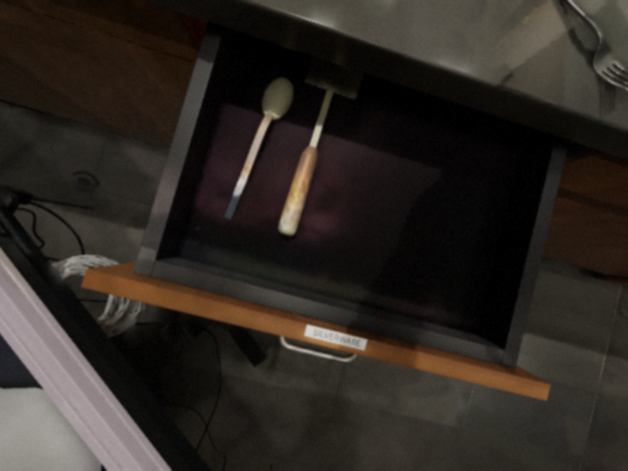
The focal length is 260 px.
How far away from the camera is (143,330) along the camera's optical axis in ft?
3.583

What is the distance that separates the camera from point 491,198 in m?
0.373

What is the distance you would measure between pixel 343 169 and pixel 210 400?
117.7cm

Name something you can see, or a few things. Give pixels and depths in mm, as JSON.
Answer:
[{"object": "turner", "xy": [334, 80], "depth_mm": 355}, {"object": "spoon", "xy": [284, 89], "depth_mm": 345}, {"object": "silver fork", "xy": [602, 57], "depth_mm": 255}]

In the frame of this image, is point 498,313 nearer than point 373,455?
Yes

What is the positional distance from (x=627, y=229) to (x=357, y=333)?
69.6 cm

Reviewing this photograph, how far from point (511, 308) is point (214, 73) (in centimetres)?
45.2

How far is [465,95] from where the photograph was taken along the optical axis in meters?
0.271

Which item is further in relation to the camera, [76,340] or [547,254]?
[547,254]

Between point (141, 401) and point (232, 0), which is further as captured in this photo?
point (141, 401)

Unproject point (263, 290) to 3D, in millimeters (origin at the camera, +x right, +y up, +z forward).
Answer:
(-57, -61, 297)

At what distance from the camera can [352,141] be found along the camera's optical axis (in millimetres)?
359

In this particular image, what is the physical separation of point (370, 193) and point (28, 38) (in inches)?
24.90

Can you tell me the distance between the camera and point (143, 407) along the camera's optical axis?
29.9 cm

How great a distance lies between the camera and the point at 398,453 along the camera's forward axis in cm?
116.3

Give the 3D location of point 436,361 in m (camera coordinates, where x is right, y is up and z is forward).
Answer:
(0.133, -0.136, 0.286)

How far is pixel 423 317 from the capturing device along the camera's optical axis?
363 mm

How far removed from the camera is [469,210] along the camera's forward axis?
37.0 cm
